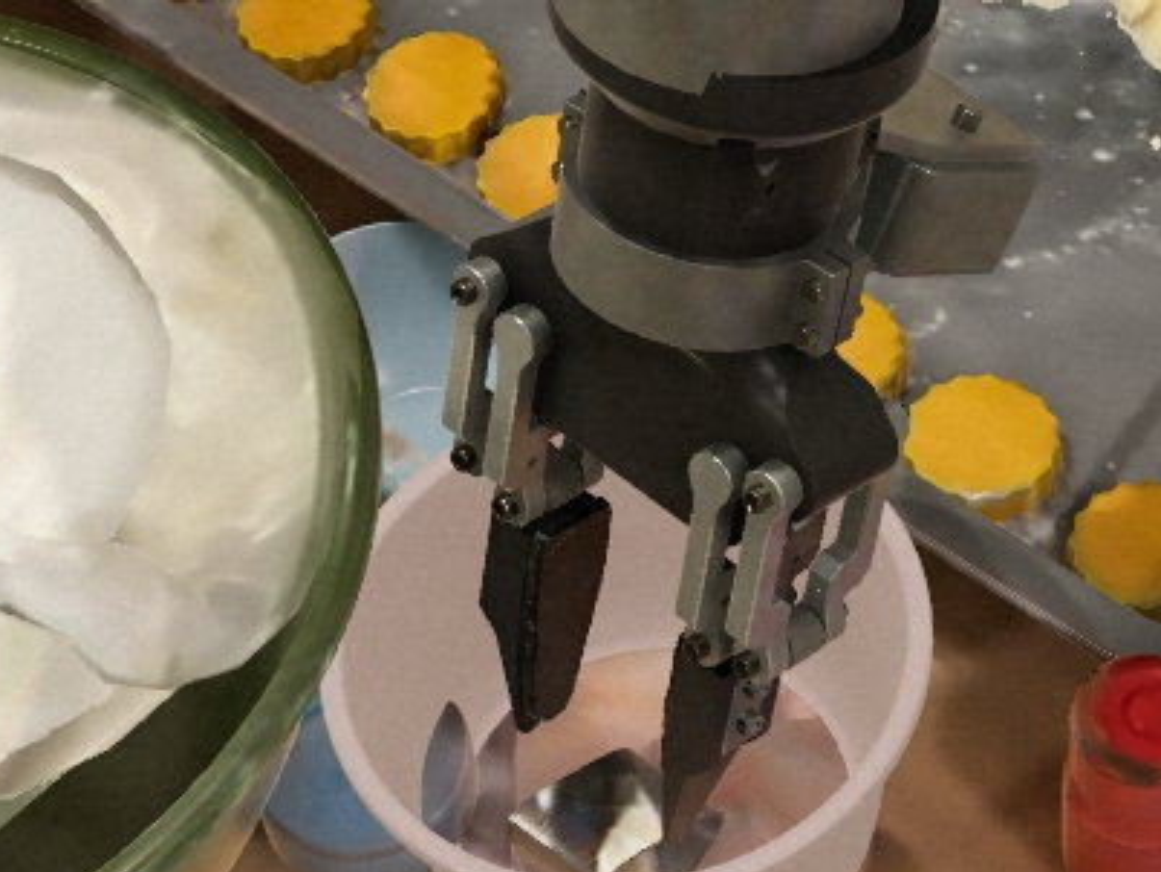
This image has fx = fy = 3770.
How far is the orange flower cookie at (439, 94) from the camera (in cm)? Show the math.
Real size ≈ 3.6 cm
Opposite edges: (367, 115), (504, 76)
Apparent size = √((504 − 367)² + (115 − 76)²) = 142 px
Distance from the camera = focal length × real size ÷ apparent size = 3770 × 3.6 ÷ 142 = 95.6 cm
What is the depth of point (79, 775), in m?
0.875
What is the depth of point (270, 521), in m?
0.772
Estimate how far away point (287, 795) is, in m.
0.848
